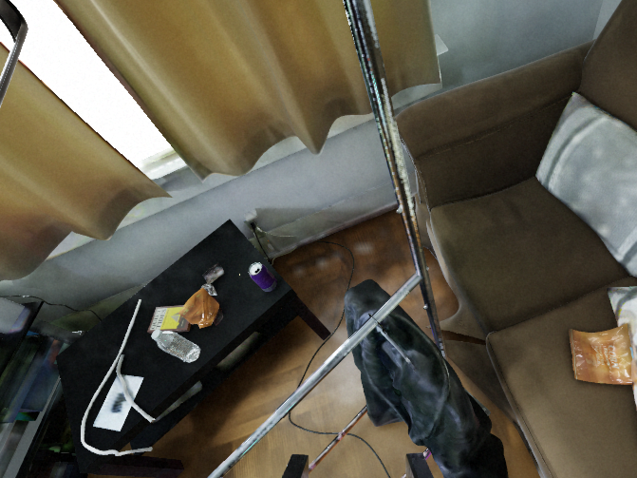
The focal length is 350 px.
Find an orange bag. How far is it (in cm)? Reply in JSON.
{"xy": [601, 360], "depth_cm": 89.0}
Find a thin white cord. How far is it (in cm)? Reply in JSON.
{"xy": [124, 341], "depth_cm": 138.7}
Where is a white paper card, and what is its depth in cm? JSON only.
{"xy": [121, 409], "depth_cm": 123.8}
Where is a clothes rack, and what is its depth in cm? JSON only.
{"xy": [367, 46], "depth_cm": 36.2}
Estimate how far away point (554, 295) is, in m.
1.052
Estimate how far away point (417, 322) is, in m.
1.612
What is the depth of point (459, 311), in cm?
143.2
